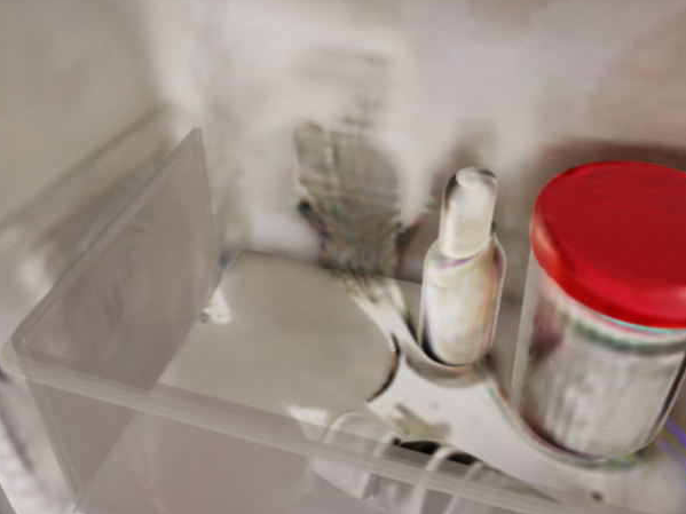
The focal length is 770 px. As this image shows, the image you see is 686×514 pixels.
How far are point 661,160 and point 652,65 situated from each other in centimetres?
2.9

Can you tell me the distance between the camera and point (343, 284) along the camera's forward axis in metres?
0.27

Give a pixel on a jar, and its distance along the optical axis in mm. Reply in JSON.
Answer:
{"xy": [617, 388], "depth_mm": 191}

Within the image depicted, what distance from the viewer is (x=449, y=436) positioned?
0.726ft

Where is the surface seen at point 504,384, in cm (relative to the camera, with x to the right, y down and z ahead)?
(5.0, 3.9, 23.6)

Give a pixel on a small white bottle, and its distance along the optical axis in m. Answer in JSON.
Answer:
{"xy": [442, 338], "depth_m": 0.234}

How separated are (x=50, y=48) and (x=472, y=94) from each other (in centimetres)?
11.4

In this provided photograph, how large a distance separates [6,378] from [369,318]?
0.386 ft

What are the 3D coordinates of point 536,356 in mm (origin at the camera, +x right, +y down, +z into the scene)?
(51, 26, 202)

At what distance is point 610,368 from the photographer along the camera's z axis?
18.7cm

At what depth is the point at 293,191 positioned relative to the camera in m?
0.26

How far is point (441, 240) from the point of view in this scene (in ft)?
0.69

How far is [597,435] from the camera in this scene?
204mm

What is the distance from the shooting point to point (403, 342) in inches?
9.83

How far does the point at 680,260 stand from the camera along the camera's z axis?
176mm

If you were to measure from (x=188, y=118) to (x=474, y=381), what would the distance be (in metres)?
0.12

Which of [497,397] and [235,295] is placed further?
[235,295]

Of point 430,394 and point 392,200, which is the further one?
point 392,200

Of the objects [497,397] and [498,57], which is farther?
[497,397]
